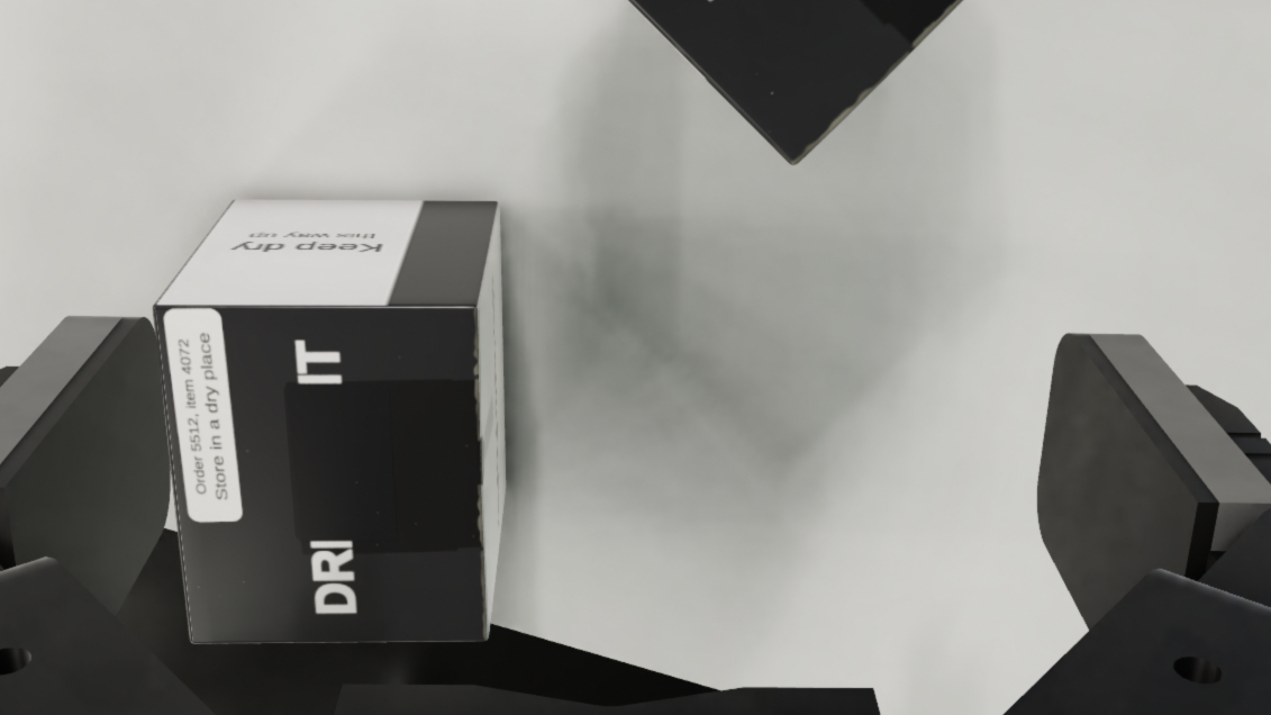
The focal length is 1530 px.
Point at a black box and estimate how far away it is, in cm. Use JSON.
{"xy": [272, 433], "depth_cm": 22.9}
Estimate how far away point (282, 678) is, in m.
0.431
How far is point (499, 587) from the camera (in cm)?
30.2
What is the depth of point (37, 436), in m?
0.115
